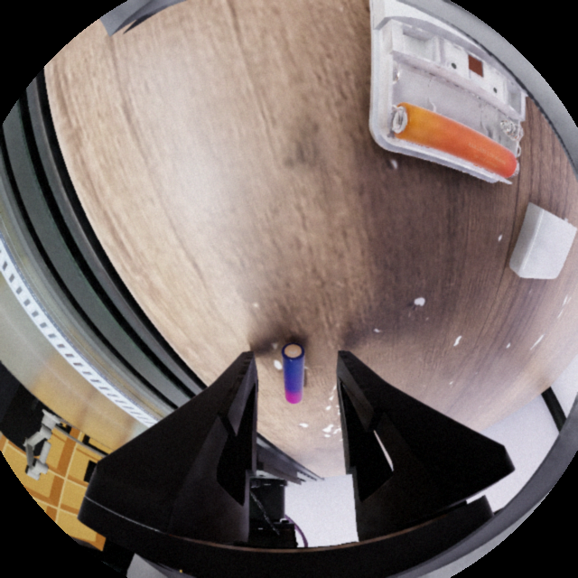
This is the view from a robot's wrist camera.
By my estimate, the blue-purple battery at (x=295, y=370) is 0.096 m from the camera.
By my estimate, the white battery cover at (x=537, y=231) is 0.054 m from the camera.
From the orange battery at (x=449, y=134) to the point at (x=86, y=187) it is 0.116 m.
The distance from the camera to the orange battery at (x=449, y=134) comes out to 0.036 m.
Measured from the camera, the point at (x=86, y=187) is 0.055 m away.
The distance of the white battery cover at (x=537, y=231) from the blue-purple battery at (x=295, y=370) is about 0.129 m.
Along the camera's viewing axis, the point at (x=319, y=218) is 0.068 m out.
